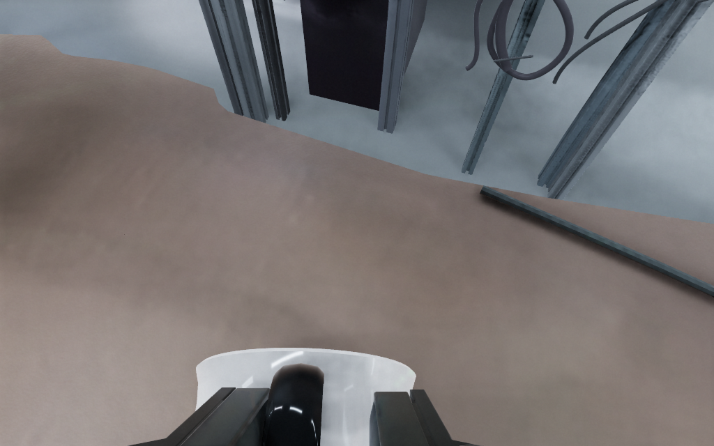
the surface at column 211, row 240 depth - 10.8 inches
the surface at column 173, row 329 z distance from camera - 9.7 inches
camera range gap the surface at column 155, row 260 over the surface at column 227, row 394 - 5.4 inches
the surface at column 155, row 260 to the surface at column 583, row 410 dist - 9.9 inches
